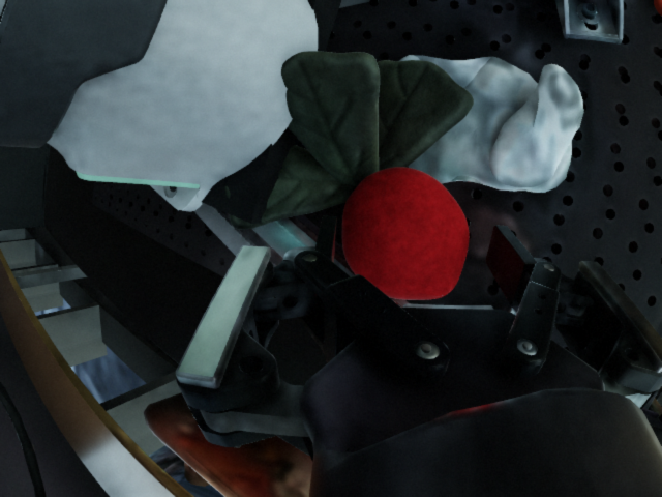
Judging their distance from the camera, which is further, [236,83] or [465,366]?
[236,83]

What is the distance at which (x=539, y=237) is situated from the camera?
0.539ft

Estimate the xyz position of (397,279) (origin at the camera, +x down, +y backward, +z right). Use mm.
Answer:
(14, -156, 31)

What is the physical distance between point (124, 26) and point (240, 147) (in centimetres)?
9.0

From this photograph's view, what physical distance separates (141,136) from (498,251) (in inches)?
6.70

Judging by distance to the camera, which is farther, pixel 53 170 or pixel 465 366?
pixel 53 170

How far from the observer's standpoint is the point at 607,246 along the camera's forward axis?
5.69 inches

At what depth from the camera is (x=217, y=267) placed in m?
0.279

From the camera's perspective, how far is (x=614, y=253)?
143 millimetres

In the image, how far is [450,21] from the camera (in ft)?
0.561

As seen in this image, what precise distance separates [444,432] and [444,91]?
0.167 meters

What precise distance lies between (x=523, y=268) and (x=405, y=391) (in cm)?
8.3

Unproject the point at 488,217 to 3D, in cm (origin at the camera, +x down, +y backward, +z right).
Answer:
(-1.7, -17.7, 9.0)

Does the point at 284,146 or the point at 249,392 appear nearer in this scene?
the point at 249,392

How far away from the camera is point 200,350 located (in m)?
0.071

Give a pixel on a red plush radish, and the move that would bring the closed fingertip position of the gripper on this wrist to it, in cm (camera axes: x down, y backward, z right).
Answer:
[409, 253], offset (1.1, 1.8, -0.7)

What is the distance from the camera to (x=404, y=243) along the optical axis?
149 millimetres

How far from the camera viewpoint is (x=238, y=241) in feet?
0.696
